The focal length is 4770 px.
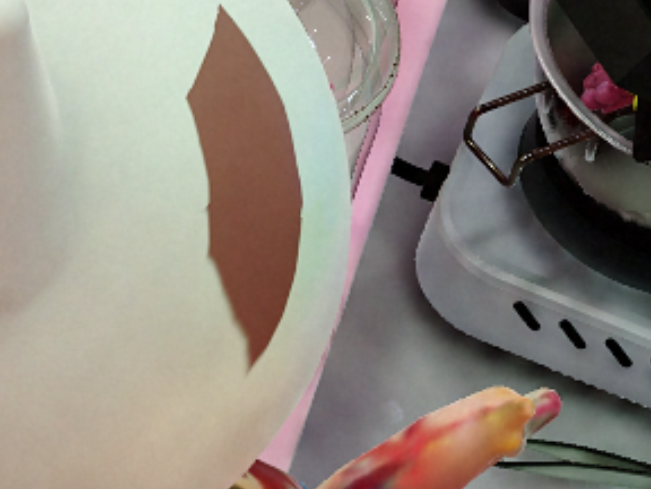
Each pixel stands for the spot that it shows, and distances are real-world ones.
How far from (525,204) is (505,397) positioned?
26.54 inches

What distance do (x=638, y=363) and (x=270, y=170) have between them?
2.320ft

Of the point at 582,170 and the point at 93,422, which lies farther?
the point at 582,170

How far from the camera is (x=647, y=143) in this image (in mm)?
1680

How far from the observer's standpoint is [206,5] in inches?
42.93

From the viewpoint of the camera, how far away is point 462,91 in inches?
75.34

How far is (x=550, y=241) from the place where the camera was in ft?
5.90

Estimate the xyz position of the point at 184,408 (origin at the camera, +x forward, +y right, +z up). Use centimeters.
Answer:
(109.5, -3.2, -3.8)

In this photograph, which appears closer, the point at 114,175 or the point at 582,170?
the point at 114,175

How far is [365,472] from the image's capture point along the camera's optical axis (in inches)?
45.38

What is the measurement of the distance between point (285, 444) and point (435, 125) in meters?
0.51

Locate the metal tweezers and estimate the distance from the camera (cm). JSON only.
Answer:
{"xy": [622, 474], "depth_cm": 178.9}

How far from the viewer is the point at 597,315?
5.849ft

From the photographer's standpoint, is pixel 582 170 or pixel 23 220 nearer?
pixel 23 220

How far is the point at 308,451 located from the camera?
1773 mm

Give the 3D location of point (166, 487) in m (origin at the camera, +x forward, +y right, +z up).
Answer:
(1.112, -0.037, -0.057)

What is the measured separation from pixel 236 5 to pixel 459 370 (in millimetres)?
726

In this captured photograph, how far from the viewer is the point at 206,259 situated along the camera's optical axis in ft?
3.55
